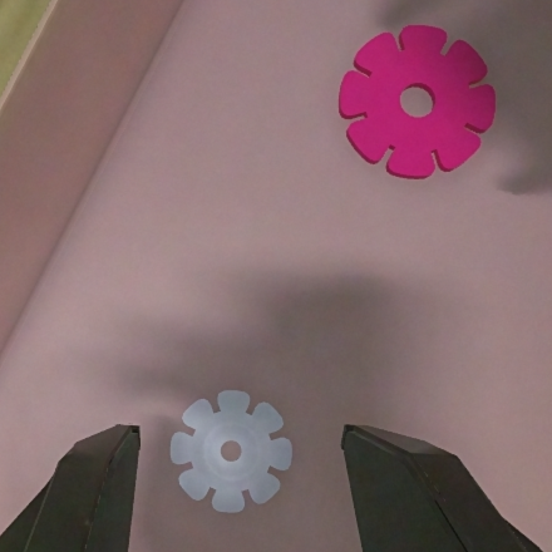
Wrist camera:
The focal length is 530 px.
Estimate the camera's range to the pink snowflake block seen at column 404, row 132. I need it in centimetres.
16.1 cm

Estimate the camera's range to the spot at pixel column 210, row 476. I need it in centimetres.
12.9 cm

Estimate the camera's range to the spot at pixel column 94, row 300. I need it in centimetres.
13.9 cm

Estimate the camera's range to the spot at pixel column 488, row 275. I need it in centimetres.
15.6 cm

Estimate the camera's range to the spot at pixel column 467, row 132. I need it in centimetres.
16.3 cm

